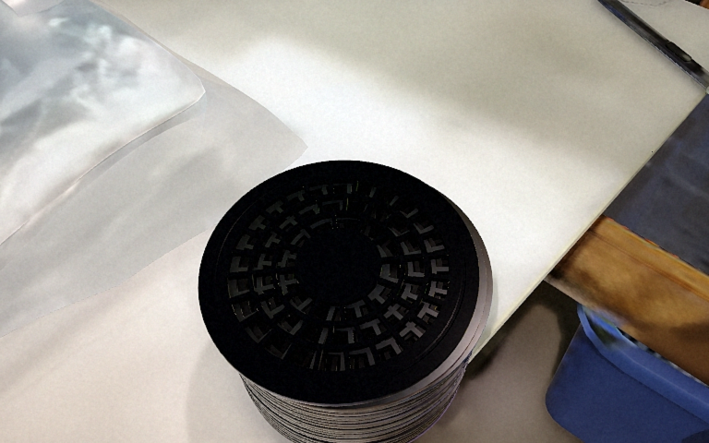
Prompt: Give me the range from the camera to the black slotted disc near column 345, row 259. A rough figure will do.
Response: I'd estimate 8 inches.

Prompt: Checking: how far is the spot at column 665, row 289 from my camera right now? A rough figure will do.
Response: Estimated at 14 inches.

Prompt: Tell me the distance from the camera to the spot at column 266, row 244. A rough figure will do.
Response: I'd estimate 8 inches.

